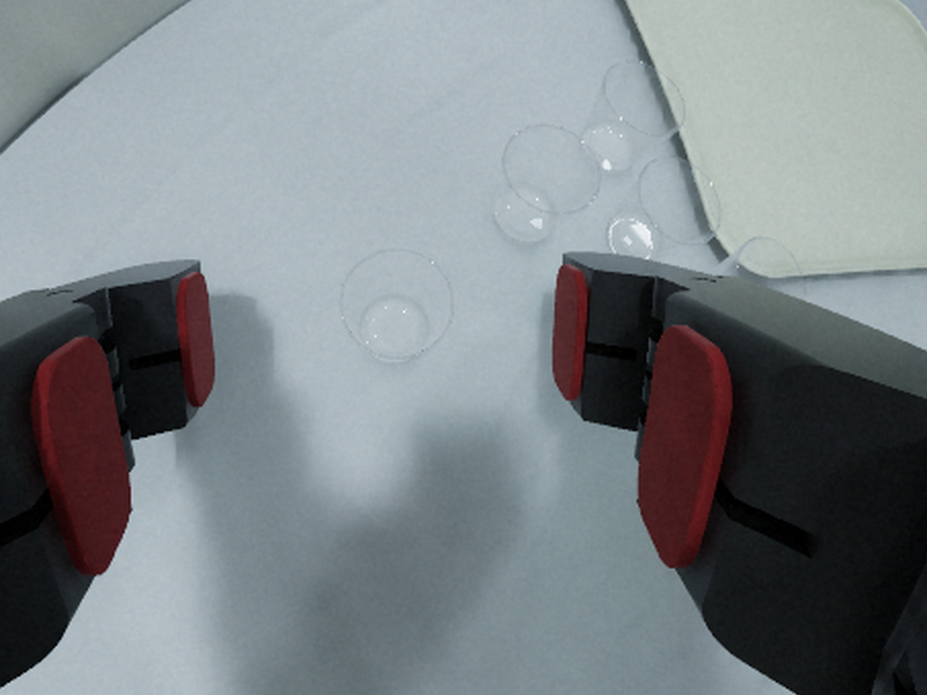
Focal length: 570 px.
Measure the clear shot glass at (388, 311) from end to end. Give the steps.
Real size: about 3.3 cm
Endpoints: (357, 343), (436, 263)
Size in pixels = sqrt((436 - 357)^2 + (343 - 263)^2) = 112 px
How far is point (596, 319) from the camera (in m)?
0.127
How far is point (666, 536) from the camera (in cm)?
7.7
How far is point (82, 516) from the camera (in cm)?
7.2
